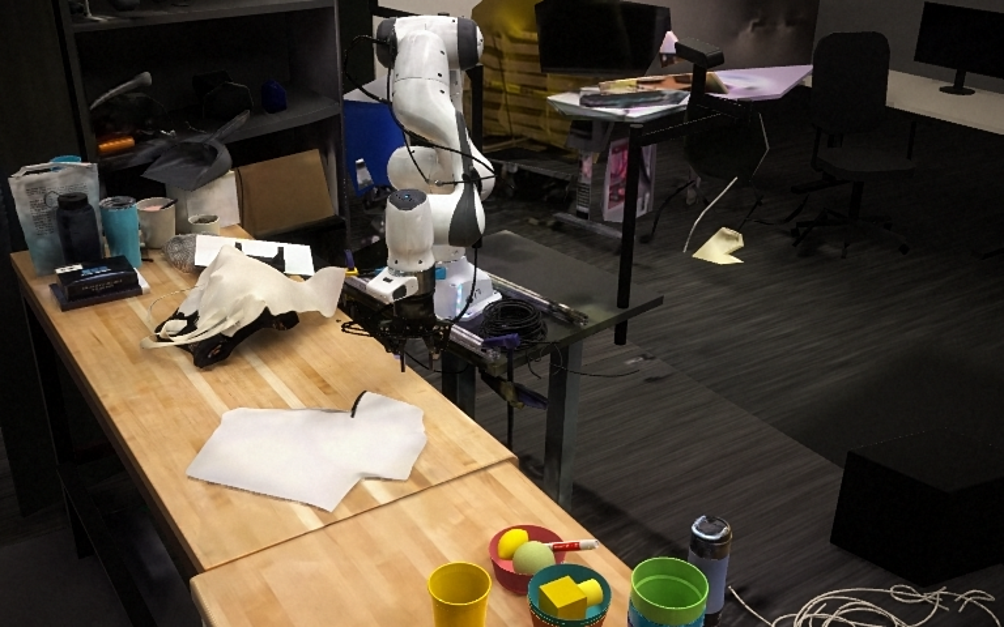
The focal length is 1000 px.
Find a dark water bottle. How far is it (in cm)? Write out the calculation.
Location: (79, 239)
Edges: (74, 210), (83, 262)
Span in the image = √((83 - 74)² + (262 - 210)²) = 53 px
Actual span ≈ 13.4 cm
Distance from the camera = focal length · actual span / span in the image = 1000 · 13.4 / 53 = 252.8 cm
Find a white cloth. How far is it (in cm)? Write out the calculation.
Location: (235, 457)
Edges: (185, 473), (425, 440)
Span in the image = √((425 - 185)² + (473 - 440)²) = 242 px
Actual span ≈ 43.3 cm
Distance from the camera = focal length · actual span / span in the image = 1000 · 43.3 / 242 = 178.9 cm
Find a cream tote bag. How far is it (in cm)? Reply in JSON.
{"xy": [229, 301], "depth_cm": 219.5}
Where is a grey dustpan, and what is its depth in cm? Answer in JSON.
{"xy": [211, 157], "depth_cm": 289.6}
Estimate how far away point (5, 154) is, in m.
2.810
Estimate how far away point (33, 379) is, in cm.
307.0
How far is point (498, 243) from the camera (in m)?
2.775
